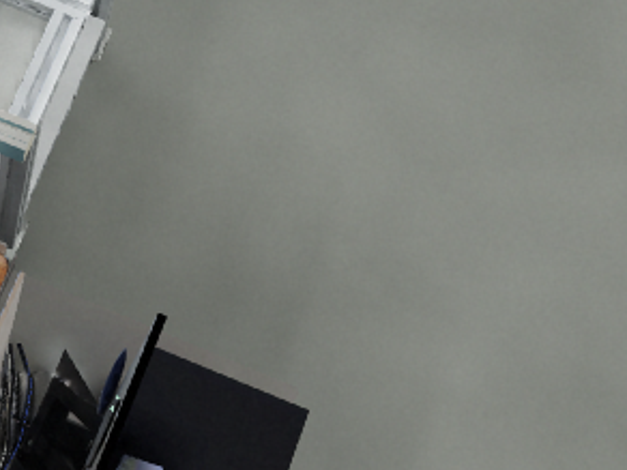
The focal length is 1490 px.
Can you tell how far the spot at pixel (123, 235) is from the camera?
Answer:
About 2.4 meters from the camera.
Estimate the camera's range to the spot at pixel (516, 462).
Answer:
I'd say 2.4 meters.
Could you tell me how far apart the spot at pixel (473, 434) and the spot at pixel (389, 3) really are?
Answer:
Close to 0.8 meters.
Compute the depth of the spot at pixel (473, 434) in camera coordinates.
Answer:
The spot at pixel (473, 434) sits about 2.4 meters away.
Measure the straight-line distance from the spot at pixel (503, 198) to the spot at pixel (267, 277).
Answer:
It's about 0.4 meters.
